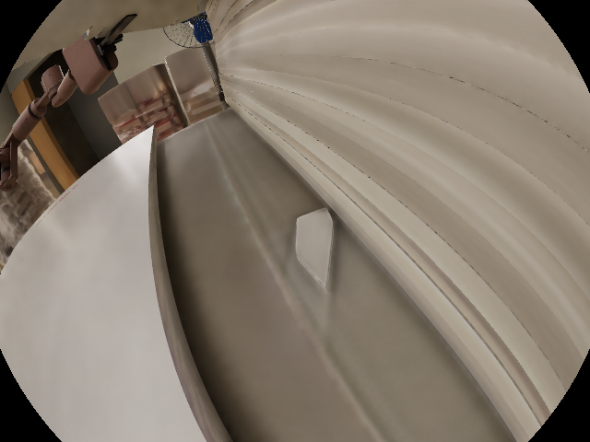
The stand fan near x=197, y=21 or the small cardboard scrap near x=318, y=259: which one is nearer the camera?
small cardboard scrap
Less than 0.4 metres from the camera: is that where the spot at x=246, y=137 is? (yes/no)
yes
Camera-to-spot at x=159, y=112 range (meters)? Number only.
1.142
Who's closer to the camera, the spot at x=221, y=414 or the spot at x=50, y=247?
spot at x=221, y=414
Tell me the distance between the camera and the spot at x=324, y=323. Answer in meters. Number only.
0.063
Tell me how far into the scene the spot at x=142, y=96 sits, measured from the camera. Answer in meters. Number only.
1.011
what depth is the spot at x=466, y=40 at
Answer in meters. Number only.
0.017
